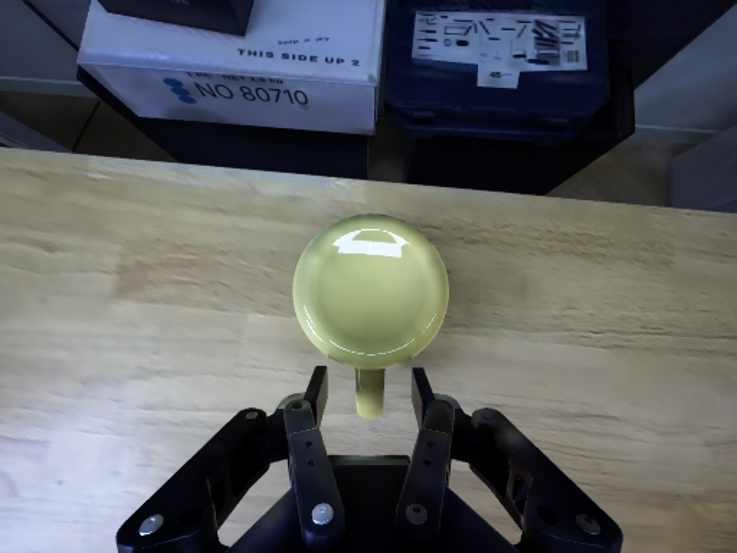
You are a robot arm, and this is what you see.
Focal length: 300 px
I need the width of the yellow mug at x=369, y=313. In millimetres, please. I'd say 80 mm.
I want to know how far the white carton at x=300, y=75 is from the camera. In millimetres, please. It's roughly 418 mm from the lens.
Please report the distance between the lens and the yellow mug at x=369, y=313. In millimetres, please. It's about 156 mm away.
